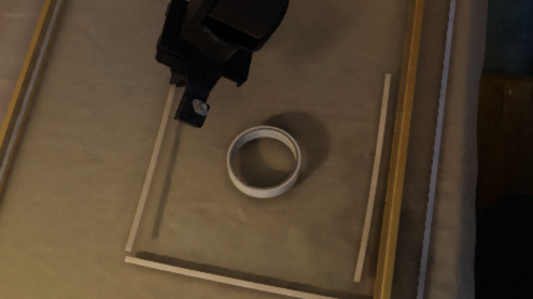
To fit around the tape roll at column 292, row 180, the fingers should spread 8.0 centimeters.
The direct distance between the short strip at column 374, row 182 and the tape roll at column 292, row 180 works out to 8.9 centimeters.
